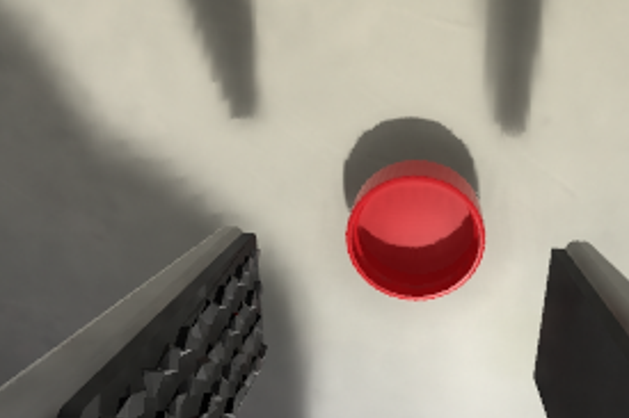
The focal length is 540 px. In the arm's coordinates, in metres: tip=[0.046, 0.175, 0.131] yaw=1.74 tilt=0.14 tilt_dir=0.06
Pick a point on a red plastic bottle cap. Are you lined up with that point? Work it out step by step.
Red plastic bottle cap: pixel (417, 227)
Where the gripper would land: (410, 216)
Error right in the image ≈ 0.001 m
Error up in the image ≈ -0.003 m
Image right, in the arm's axes = (cos(yaw), sin(yaw)) = (cos(1.74), sin(1.74)) = (-0.168, 0.986)
Image up, in the arm's axes = (-sin(yaw), cos(yaw)) = (-0.986, -0.168)
Move = error right × image right + error up × image up = 0.001 × (-0.168, 0.986) + (-0.003) × (-0.986, -0.168) = (0.003, 0.001) m
Target = tip + move = (0.046, 0.175) + (0.003, 0.001) = (0.049, 0.176) m
Length of the move = √(0.003² + 0.001²) = 0.003 m
Lined up (within 0.02 m)? 0.003 < 0.02, so yes
